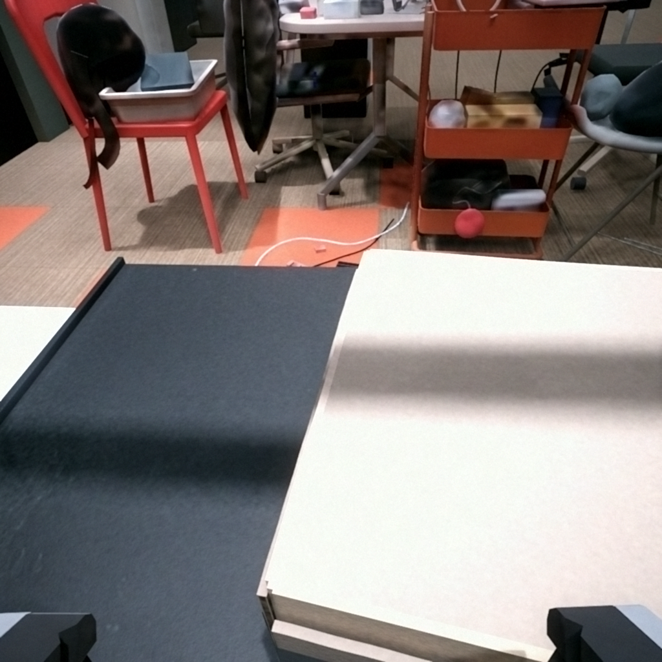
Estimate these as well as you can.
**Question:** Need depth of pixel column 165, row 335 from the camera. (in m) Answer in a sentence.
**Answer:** Pixel column 165, row 335 lies at roughly 0.374 m from the camera.

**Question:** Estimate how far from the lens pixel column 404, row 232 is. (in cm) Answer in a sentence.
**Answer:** Pixel column 404, row 232 appears at a camera distance of 189.6 cm.

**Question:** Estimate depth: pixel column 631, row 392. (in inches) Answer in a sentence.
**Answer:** The estimated depth of pixel column 631, row 392 from the camera is 7.1 in.

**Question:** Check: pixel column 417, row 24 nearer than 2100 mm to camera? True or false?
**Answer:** True

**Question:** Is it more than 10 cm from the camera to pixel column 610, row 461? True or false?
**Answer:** True

